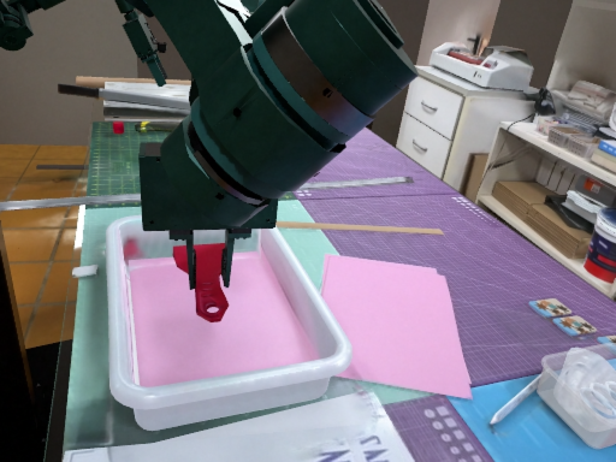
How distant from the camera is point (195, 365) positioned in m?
0.619

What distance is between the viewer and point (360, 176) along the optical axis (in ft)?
4.332

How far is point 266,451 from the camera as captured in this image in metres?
0.530

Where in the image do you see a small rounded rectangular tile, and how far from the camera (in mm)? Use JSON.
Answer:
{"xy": [570, 324], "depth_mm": 808}

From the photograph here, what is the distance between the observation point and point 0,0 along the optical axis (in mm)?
1120

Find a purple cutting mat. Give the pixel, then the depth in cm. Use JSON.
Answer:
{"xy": [507, 266], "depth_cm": 96.9}

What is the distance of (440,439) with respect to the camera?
0.577 meters

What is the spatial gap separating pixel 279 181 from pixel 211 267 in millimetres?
443

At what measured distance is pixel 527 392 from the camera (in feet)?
2.123

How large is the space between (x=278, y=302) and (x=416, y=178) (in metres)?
0.736

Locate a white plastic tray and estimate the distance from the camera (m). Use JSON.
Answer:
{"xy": [298, 301], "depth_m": 0.696}

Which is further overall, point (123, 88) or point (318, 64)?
point (123, 88)

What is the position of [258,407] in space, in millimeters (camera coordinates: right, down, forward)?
(-58, 204, 571)

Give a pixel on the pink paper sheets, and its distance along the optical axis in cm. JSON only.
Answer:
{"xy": [422, 350], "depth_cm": 70.9}

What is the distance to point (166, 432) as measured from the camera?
54.3 centimetres

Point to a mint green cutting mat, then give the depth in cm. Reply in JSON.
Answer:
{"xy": [83, 425], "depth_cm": 54.0}

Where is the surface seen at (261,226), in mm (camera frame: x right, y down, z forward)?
(-54, -5, 578)

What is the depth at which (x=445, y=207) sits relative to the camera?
47.13 inches

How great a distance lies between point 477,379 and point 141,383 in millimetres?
438

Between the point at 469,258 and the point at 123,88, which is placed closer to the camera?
the point at 469,258

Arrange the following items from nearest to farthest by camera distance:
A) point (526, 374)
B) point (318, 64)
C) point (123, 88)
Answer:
point (318, 64), point (526, 374), point (123, 88)

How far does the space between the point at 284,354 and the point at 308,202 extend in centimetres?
52.7
